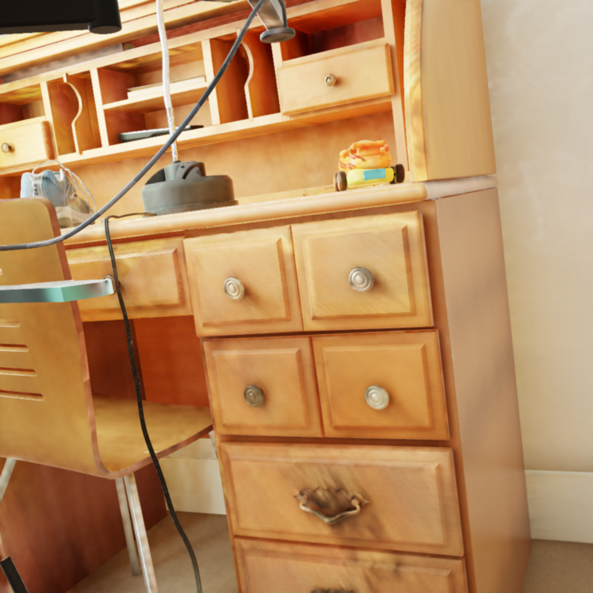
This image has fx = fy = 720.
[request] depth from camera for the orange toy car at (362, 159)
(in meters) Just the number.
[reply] 0.996
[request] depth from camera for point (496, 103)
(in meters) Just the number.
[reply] 1.346
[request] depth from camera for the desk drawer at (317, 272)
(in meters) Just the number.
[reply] 0.937
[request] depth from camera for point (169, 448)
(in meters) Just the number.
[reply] 1.130
